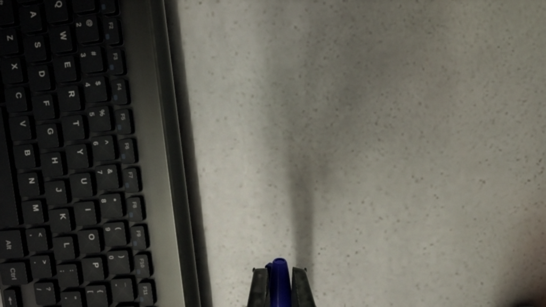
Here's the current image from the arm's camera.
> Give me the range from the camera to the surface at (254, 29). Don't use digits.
eighteen centimetres
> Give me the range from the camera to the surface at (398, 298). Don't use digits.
nineteen centimetres
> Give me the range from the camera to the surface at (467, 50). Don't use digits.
eighteen centimetres
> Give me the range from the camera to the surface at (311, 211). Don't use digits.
eighteen centimetres
